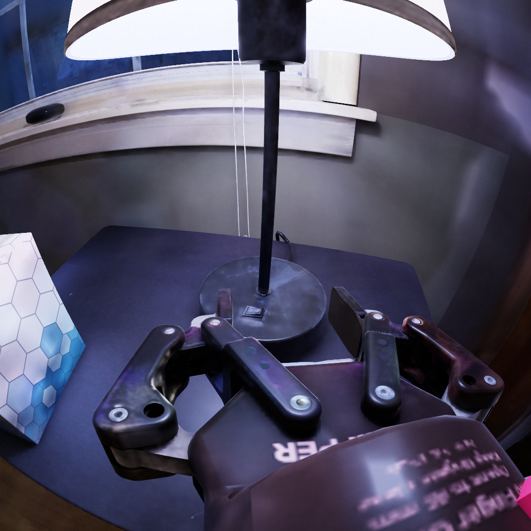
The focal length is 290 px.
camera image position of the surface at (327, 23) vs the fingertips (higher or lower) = Higher
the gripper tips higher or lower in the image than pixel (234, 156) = Lower
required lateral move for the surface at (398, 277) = Right
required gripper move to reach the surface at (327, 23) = Right 0.055 m, up 0.218 m and forward 0.087 m
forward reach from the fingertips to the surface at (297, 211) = 0.340 m
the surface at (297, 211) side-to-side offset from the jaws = Right 0.092 m
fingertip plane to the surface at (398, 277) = 0.154 m
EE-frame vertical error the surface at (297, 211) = Up 0.011 m
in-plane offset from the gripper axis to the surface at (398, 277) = Right 0.188 m and down 0.040 m
